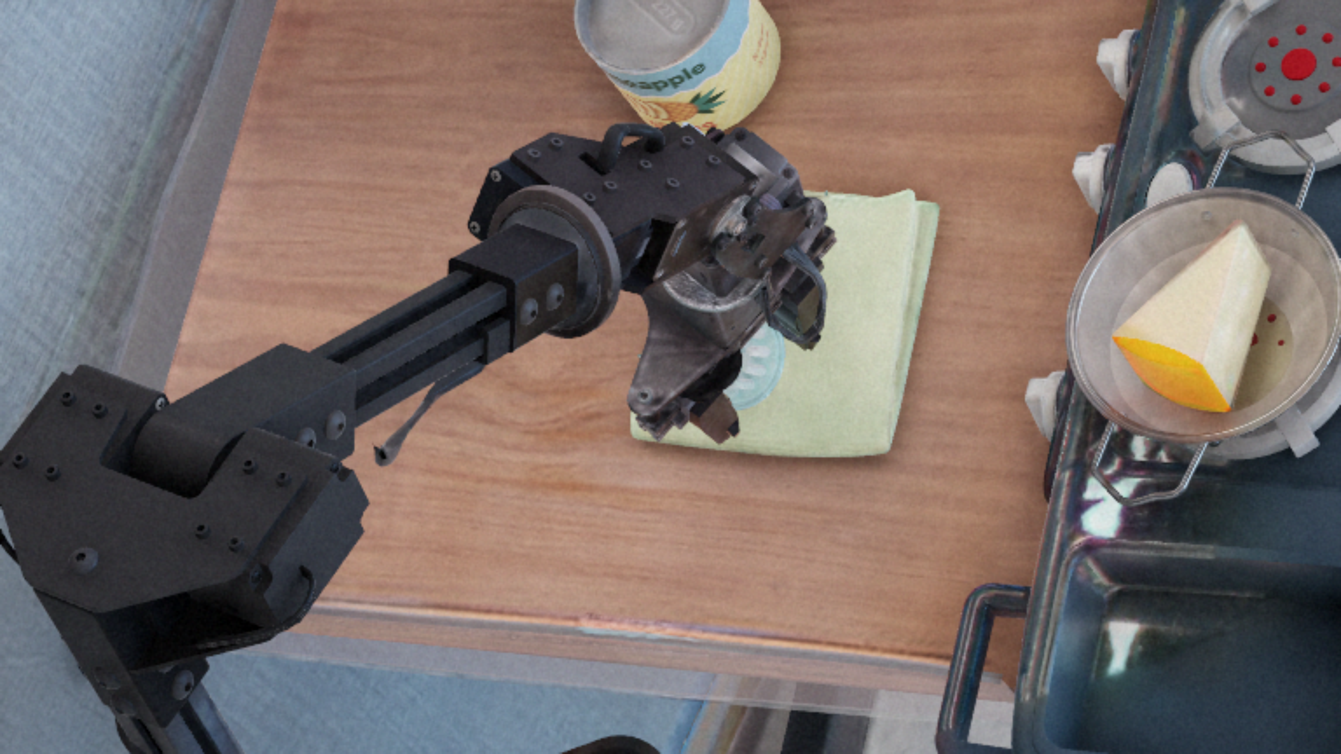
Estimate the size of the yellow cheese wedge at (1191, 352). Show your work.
Physical span ~ 5.5 cm
Endpoints: (1151, 390), (1267, 283)
Span in pixels = sqrt((1267 - 1151)**2 + (390 - 283)**2) = 158 px
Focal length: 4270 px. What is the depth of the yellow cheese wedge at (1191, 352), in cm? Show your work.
Distance from the camera = focal length * physical span / span in pixels = 4270 * 5.5 / 158 = 148.6 cm
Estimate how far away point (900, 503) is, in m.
1.571
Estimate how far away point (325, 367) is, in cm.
125.7
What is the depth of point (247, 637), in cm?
119.0
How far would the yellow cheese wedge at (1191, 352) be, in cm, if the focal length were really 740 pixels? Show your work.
Distance from the camera = focal length * physical span / span in pixels = 740 * 5.5 / 158 = 25.8 cm
